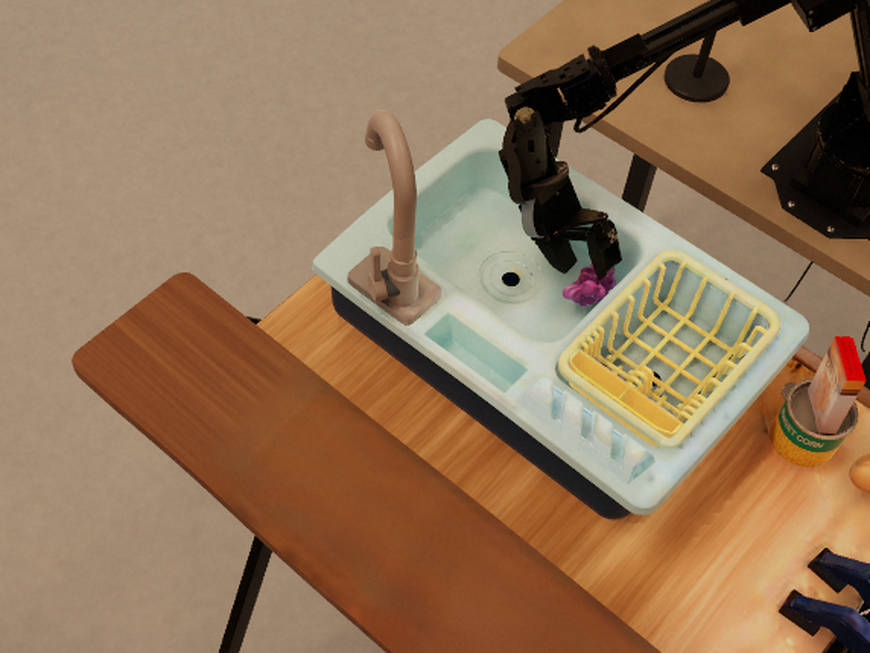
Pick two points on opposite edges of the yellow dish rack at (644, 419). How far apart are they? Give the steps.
True size ~ 13.1 cm
Edges: (615, 298), (725, 395)
Apparent size = sqrt((725 - 615)**2 + (395 - 298)**2) = 147 px
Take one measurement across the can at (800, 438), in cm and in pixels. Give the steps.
True size ~ 5.8 cm
Edges: (772, 422), (831, 456)
Apparent size = sqrt((831 - 772)**2 + (456 - 422)**2) = 68 px
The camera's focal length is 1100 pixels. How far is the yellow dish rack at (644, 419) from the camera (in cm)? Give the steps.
Distance from the camera = focal length * true size / apparent size = 1100 * 13.1 / 147 = 98.0 cm
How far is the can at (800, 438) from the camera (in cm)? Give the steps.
Distance from the camera = focal length * true size / apparent size = 1100 * 5.8 / 68 = 93.8 cm
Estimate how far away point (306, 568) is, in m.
0.851
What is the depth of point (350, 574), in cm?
84.8
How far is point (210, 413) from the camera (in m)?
0.926
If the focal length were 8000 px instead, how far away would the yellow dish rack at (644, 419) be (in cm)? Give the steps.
Distance from the camera = focal length * true size / apparent size = 8000 * 13.1 / 147 = 712.9 cm
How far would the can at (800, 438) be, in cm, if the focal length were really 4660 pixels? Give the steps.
Distance from the camera = focal length * true size / apparent size = 4660 * 5.8 / 68 = 397.5 cm
